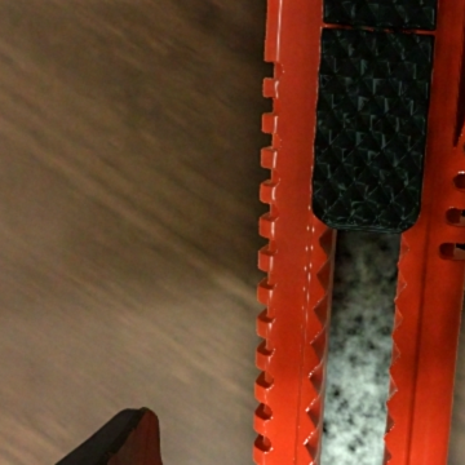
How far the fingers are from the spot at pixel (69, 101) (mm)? The gap is 64 mm.
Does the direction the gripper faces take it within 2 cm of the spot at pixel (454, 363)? yes
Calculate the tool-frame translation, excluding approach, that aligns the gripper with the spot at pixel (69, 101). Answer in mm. Move the gripper 43 mm to the left and 26 mm up.
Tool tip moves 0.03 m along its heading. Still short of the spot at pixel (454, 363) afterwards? no
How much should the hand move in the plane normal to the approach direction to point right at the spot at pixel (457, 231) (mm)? The sideways and vertical offset from the gripper's axis to the spot at pixel (457, 231) is 8 mm to the right and 18 mm up.
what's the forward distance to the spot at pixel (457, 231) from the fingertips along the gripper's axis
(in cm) Something like 2.1 cm.
